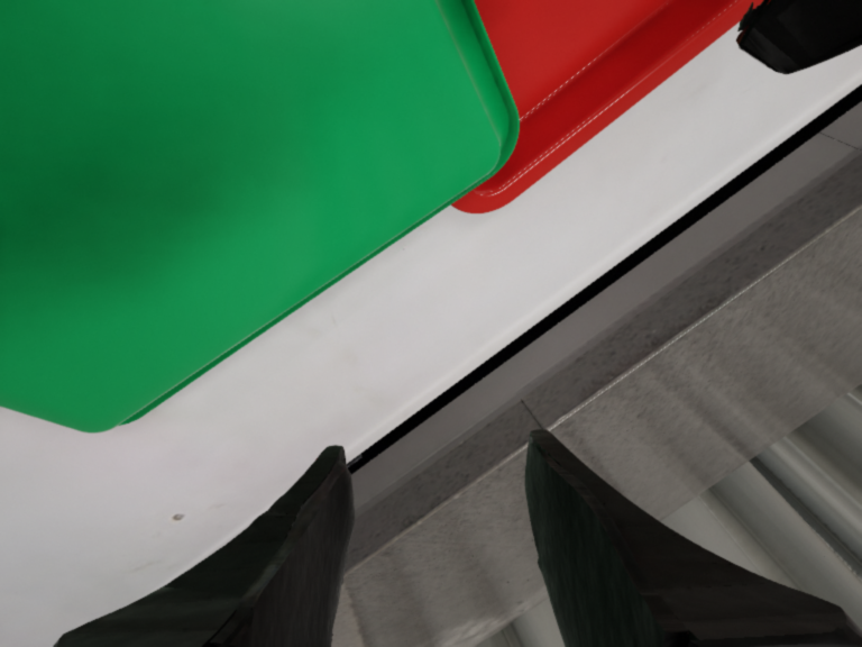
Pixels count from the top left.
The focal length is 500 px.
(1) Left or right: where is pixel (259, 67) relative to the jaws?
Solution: left
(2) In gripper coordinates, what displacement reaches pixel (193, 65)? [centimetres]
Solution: 8.9 centimeters to the left, 10.2 centimeters up and 9.5 centimeters forward
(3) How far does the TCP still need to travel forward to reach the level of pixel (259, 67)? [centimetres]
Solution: 10.3 centimeters
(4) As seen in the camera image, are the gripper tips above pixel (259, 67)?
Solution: no
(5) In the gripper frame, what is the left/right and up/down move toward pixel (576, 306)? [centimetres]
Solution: 14.0 centimeters to the right and 7.2 centimeters down
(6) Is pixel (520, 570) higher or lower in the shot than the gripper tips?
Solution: lower
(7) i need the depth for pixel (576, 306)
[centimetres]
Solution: 49.2 centimeters
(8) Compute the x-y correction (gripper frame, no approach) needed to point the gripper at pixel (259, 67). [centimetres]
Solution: 6.7 centimeters to the left and 10.2 centimeters up
